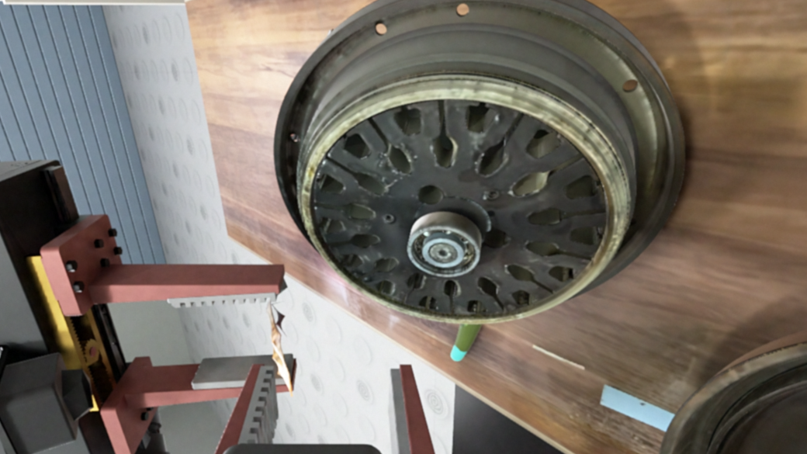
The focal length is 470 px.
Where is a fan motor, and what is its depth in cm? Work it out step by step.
Pixel: (435, 207)
Edge pixels: (296, 226), (659, 69)
Size in the image = sqrt((659 - 296)**2 + (226 - 69)**2) = 395 px
Actual size ~ 17.8 cm
Distance = focal length * actual size / size in the image = 470 * 17.8 / 395 = 21.2 cm
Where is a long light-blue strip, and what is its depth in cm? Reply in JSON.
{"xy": [656, 413], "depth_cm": 28.9}
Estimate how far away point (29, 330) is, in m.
0.167
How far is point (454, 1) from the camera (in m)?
0.191
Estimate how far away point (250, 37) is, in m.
0.549
